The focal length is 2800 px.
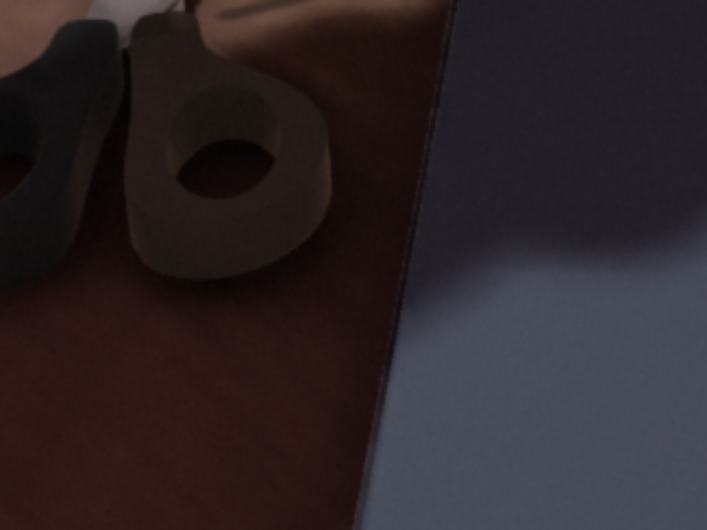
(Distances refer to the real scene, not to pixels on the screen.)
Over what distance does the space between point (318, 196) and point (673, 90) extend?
0.195ft

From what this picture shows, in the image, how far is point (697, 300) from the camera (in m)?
0.399

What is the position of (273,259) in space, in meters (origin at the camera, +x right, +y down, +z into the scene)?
(-0.013, -0.001, 0.448)

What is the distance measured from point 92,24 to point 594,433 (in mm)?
164

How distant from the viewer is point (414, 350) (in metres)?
0.396

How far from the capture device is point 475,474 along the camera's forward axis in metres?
0.372

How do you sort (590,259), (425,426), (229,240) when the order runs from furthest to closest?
(229,240) > (590,259) > (425,426)

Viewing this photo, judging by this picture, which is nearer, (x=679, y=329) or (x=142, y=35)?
(x=679, y=329)

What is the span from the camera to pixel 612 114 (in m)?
0.442

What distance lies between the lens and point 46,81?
485 millimetres

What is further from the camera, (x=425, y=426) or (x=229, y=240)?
(x=229, y=240)

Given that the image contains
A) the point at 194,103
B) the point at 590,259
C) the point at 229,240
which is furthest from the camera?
the point at 194,103

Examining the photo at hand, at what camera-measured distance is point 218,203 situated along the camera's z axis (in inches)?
17.48

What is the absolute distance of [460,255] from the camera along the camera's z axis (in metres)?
0.414

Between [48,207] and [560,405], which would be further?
[48,207]

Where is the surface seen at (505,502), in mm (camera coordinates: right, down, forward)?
(20, 31, 366)

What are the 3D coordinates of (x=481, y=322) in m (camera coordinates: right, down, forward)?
(0.018, 0.008, 0.400)

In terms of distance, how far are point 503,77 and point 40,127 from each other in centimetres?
8.0

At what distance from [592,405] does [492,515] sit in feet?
0.086

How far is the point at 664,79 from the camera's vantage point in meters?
0.449

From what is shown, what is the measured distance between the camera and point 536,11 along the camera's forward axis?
471 mm
